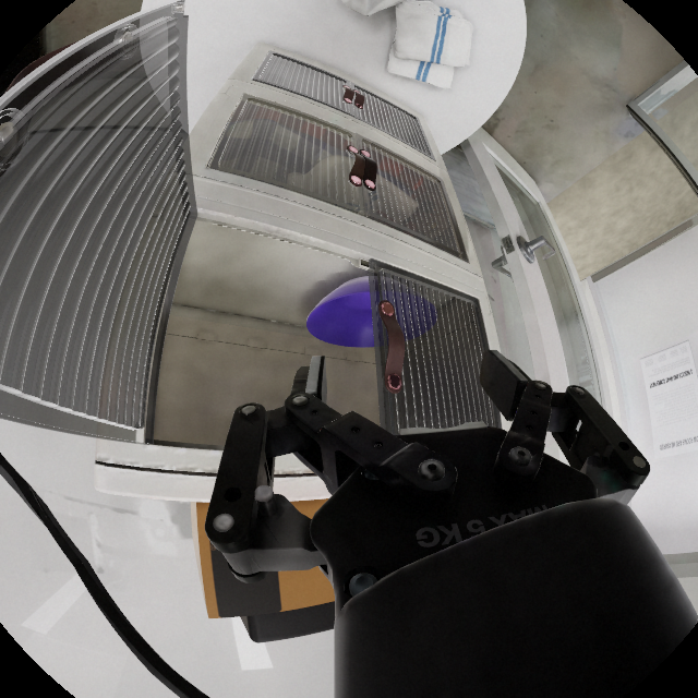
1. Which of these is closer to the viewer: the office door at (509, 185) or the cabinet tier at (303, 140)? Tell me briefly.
The cabinet tier is closer.
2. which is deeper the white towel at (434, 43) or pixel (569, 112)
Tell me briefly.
That would be pixel (569, 112).
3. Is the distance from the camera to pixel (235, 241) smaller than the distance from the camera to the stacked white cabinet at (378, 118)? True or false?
True.
